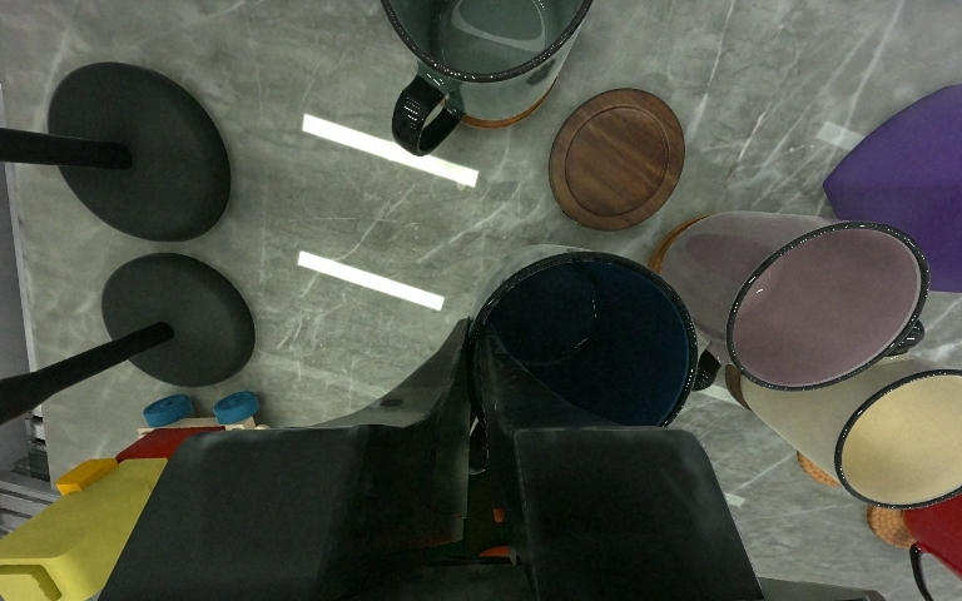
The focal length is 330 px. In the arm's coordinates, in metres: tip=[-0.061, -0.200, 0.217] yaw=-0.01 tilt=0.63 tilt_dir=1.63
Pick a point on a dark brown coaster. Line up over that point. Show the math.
Dark brown coaster: pixel (615, 144)
Where the gripper would land: (480, 259)
Offset right in the image: about 0.095 m
Offset up in the image: about 0.078 m
Image right, in the arm's axes = (cos(yaw), sin(yaw)) = (cos(-0.01), sin(-0.01)) = (1.000, -0.010)
Image up, in the arm's axes = (-sin(yaw), cos(yaw)) = (0.010, 1.000)
Move = offset right * image right + offset up * image up = 0.095 * (1.000, -0.010) + 0.078 * (0.010, 1.000) = (0.096, 0.077) m
Goal = tip + move = (-0.061, -0.200) + (0.096, 0.077) = (0.035, -0.123) m
Length of the move = sqrt(0.096^2 + 0.077^2) = 0.123 m
Lined up already (within 0.02 m)? 0.123 >= 0.02, so no
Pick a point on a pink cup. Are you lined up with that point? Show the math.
Pink cup: pixel (799, 277)
Where the gripper would land: (480, 259)
Offset right in the image: about 0.210 m
Offset up in the image: about -0.010 m
Image right, in the arm's axes = (cos(yaw), sin(yaw)) = (cos(-0.01), sin(-0.01)) = (1.000, -0.010)
Image up, in the arm's axes = (-sin(yaw), cos(yaw)) = (0.010, 1.000)
Move = offset right * image right + offset up * image up = 0.210 * (1.000, -0.010) + (-0.010) * (0.010, 1.000) = (0.210, -0.012) m
Goal = tip + move = (-0.061, -0.200) + (0.210, -0.012) = (0.149, -0.212) m
Length of the move = sqrt(0.210^2 + (-0.012)^2) = 0.210 m
Lined up (within 0.02 m)? 0.210 >= 0.02, so no
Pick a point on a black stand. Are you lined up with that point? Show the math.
Black stand: pixel (147, 304)
Where the gripper would land: (480, 259)
Offset right in the image: about -0.261 m
Offset up in the image: about -0.025 m
Image right, in the arm's axes = (cos(yaw), sin(yaw)) = (cos(-0.01), sin(-0.01)) = (1.000, -0.010)
Image up, in the arm's axes = (-sin(yaw), cos(yaw)) = (0.010, 1.000)
Move = offset right * image right + offset up * image up = -0.261 * (1.000, -0.010) + (-0.025) * (0.010, 1.000) = (-0.261, -0.022) m
Goal = tip + move = (-0.061, -0.200) + (-0.261, -0.022) = (-0.322, -0.222) m
Length of the move = sqrt((-0.261)^2 + (-0.022)^2) = 0.262 m
Lined up (within 0.02 m)? 0.262 >= 0.02, so no
